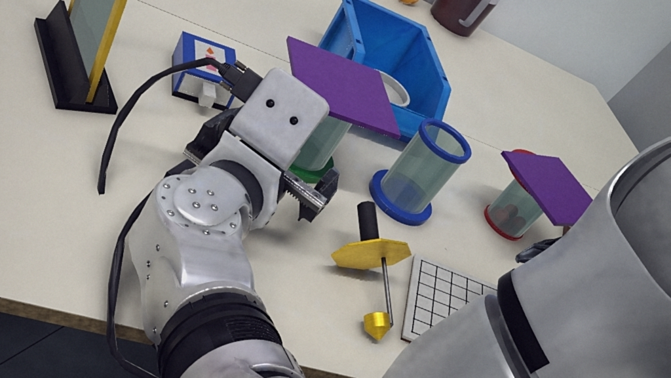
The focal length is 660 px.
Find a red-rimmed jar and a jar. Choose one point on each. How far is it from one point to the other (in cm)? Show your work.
Red-rimmed jar: at (515, 220), depth: about 70.6 cm
Jar: at (421, 155), depth: about 61.2 cm
Offset across the image: about 12.9 cm
Depth offset = 70.6 - 61.2 = 9.4 cm
Distance = sqrt(offset across the image^2 + depth offset^2) = sqrt(12.9^2 + 9.4^2) = 16.0 cm
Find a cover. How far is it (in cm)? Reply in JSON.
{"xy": [349, 88], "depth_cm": 58.5}
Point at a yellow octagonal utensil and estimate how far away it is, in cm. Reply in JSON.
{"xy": [369, 256], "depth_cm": 53.8}
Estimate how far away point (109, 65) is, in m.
0.594
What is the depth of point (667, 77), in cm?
130.0
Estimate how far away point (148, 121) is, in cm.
56.6
